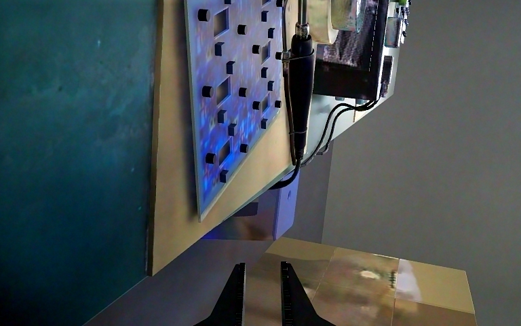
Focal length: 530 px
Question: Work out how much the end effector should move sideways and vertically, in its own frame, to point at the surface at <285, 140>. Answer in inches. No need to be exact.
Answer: right 1 in, then down 5 in

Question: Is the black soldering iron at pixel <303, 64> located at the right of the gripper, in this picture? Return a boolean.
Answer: true

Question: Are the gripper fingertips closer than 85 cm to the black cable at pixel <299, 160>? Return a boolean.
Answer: true

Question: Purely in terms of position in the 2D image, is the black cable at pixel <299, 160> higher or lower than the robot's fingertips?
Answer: higher

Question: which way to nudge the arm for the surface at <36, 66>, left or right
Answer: left

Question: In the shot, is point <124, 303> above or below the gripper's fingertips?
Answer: below

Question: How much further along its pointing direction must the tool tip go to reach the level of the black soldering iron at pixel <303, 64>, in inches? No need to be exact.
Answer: ~12 in

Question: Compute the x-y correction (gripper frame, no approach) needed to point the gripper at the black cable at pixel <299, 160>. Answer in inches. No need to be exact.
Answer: right 1 in, then down 6 in

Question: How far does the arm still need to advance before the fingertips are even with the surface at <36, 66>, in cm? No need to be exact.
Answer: ~3 cm

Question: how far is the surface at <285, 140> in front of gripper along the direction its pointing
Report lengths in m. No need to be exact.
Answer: ~0.32 m

